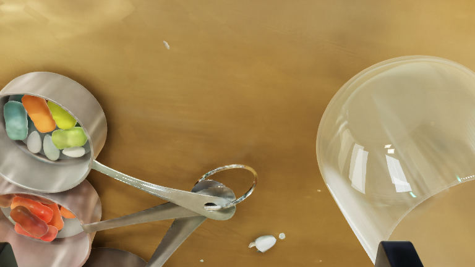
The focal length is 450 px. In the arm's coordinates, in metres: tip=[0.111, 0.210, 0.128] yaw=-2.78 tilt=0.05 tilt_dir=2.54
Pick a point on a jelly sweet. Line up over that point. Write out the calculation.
Jelly sweet: at (33, 229)
Where the gripper would land: (210, 45)
Offset right in the image ~ -0.107 m
Offset up in the image ~ -0.103 m
Image right, in the arm's axes = (cos(yaw), sin(yaw)) = (cos(-2.78), sin(-2.78)) = (-0.935, -0.354)
Image up, in the arm's axes = (-sin(yaw), cos(yaw)) = (0.354, -0.935)
Move = offset right * image right + offset up * image up = -0.107 * (-0.935, -0.354) + (-0.103) * (0.354, -0.935) = (0.064, 0.134) m
Target = tip + move = (0.111, 0.210) + (0.064, 0.134) = (0.175, 0.344) m
Length of the move = sqrt(0.064**2 + 0.134**2) = 0.148 m
Lined up before the move (within 0.02 m)? 0.148 >= 0.02, so no
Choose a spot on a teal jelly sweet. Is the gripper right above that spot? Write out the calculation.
Teal jelly sweet: at (16, 125)
Where the gripper would land: (210, 45)
Offset right in the image ~ -0.107 m
Offset up in the image ~ -0.041 m
Image right, in the arm's axes = (cos(yaw), sin(yaw)) = (cos(-2.78), sin(-2.78)) = (-0.935, -0.354)
Image up, in the arm's axes = (-sin(yaw), cos(yaw)) = (0.354, -0.935)
Move = offset right * image right + offset up * image up = -0.107 * (-0.935, -0.354) + (-0.041) * (0.354, -0.935) = (0.086, 0.076) m
Target = tip + move = (0.111, 0.210) + (0.086, 0.076) = (0.197, 0.286) m
Length of the move = sqrt(0.086**2 + 0.076**2) = 0.115 m
Lined up (within 0.02 m)? 0.115 >= 0.02, so no
